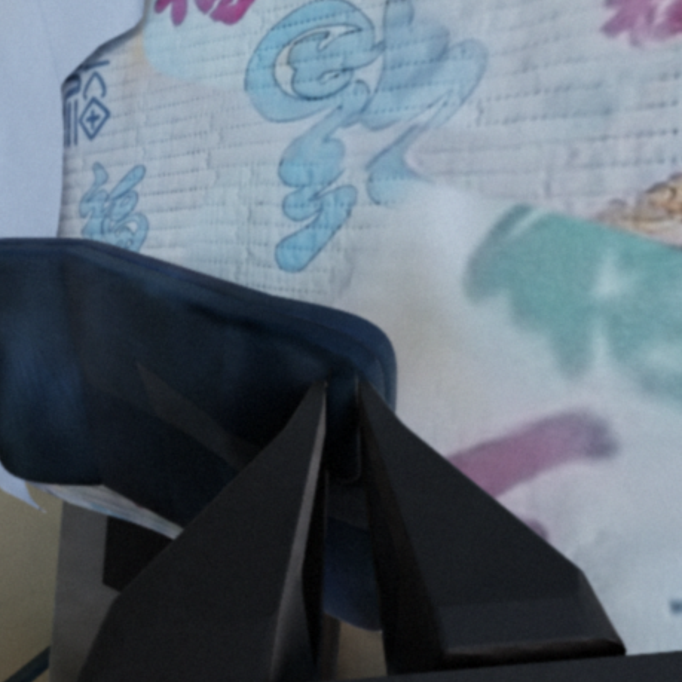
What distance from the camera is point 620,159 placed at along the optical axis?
13.7cm

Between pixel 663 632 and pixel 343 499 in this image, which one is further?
pixel 663 632

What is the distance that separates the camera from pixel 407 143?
0.552ft

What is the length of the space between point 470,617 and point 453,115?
0.622 feet

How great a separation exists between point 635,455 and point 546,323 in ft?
0.21

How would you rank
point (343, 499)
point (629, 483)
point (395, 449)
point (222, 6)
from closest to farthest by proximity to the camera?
point (395, 449) → point (343, 499) → point (629, 483) → point (222, 6)

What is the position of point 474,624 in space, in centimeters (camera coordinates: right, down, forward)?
(1.4, 2.8, 3.9)

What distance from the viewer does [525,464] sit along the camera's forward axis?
0.560 ft

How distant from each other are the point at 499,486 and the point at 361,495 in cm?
8.8

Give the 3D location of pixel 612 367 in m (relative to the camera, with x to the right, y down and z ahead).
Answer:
(0.118, 0.009, 0.151)

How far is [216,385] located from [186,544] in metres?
0.08

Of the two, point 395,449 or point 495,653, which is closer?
point 495,653

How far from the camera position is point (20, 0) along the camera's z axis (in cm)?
26.2

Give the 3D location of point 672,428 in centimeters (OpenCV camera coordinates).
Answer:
(13.8, 3.4, 14.8)

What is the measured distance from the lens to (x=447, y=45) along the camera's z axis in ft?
0.51

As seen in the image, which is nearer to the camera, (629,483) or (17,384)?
(629,483)

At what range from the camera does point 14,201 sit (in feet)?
0.97

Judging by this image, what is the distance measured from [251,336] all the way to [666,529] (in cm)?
18.7

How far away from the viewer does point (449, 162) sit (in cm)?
16.2

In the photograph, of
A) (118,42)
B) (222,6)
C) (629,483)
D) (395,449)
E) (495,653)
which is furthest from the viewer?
(118,42)

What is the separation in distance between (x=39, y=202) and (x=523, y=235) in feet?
1.17

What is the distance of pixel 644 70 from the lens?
0.13 m

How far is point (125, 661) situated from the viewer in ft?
0.13
